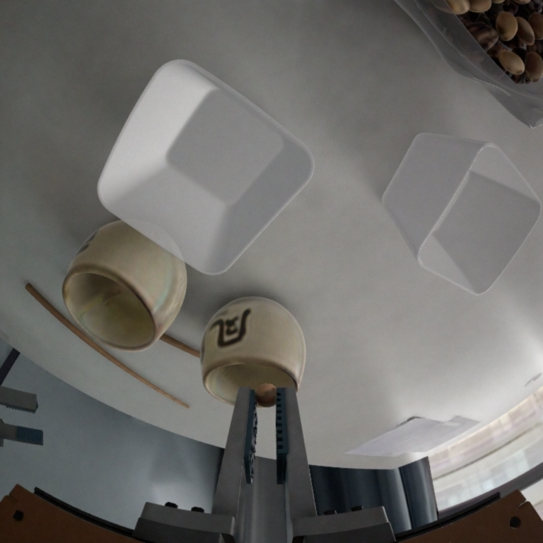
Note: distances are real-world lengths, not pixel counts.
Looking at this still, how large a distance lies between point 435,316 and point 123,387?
0.38 m

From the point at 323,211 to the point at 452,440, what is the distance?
78.6 cm

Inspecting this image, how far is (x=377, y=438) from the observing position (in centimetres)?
40.4

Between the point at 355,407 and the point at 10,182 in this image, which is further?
the point at 355,407

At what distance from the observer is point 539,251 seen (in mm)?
167

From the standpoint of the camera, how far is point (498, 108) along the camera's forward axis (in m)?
0.11

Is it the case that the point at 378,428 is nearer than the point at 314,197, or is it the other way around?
the point at 314,197

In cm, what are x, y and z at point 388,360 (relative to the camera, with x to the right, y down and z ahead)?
(12.3, 9.3, 24.9)

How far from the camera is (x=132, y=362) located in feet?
0.85

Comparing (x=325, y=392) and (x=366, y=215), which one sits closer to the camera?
(x=366, y=215)

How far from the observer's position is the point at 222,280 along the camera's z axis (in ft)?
0.62

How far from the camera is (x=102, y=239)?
0.12 m

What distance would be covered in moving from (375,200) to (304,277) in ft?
0.24

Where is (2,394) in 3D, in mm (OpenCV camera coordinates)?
(-316, 145, 170)

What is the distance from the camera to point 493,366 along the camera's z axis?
0.922 ft

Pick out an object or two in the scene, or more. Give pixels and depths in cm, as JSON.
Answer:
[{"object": "cream ceramic cup", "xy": [121, 281], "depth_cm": 11.4}, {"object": "plastic cup", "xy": [459, 225], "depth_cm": 14.2}, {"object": "clear bowl", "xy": [457, 42], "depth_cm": 5.6}, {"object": "loose sheet", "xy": [409, 430], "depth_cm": 39.6}, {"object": "nut", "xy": [263, 399], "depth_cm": 11.1}]

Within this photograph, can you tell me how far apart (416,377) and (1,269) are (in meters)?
0.51

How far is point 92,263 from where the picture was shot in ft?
0.37
